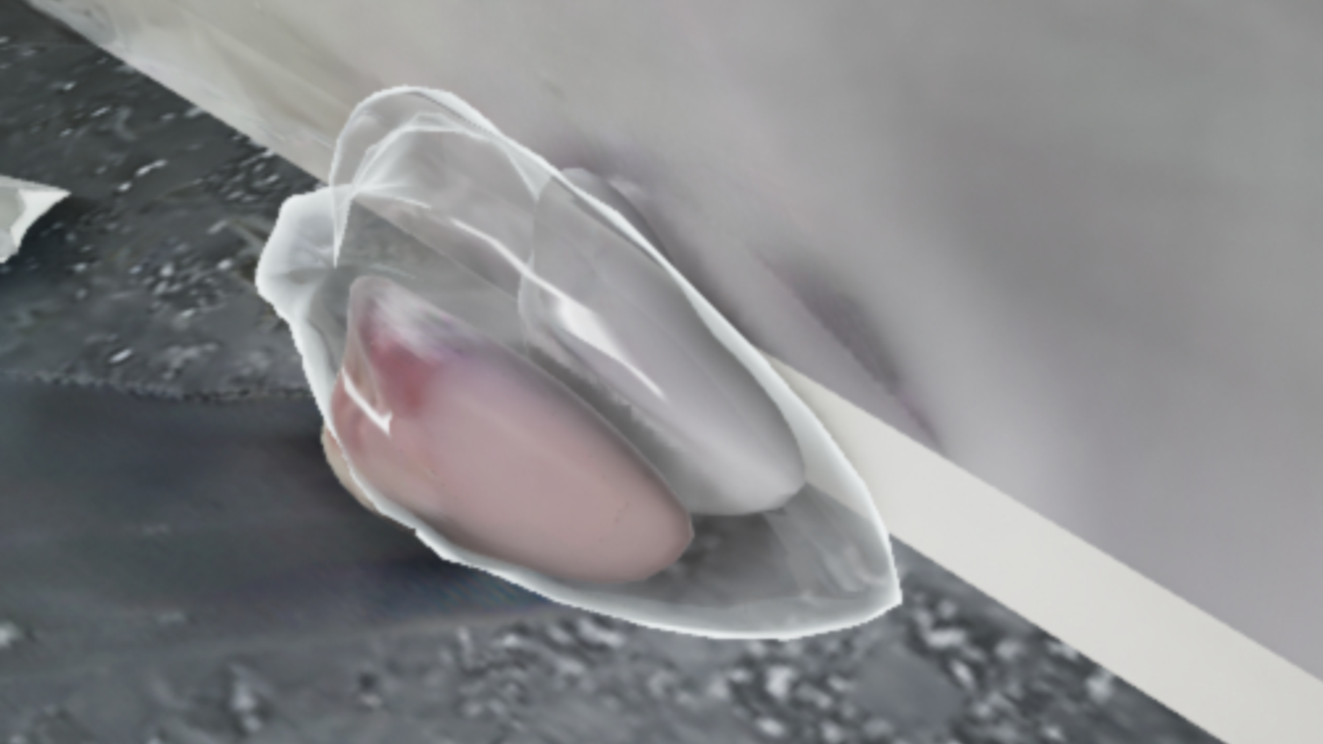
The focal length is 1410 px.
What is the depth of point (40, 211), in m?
0.331
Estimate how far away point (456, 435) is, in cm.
26.1
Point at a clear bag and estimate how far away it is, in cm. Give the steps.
Location: (419, 322)
Edge pixels: (331, 163), (740, 638)
Size in the image = sqrt((740 - 331)^2 + (638 - 163)^2) = 627 px
Physical size: about 12.0 cm
Depth = focal length * physical size / size in the image = 1410 * 12.0 / 627 = 27.0 cm
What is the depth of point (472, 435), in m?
0.260
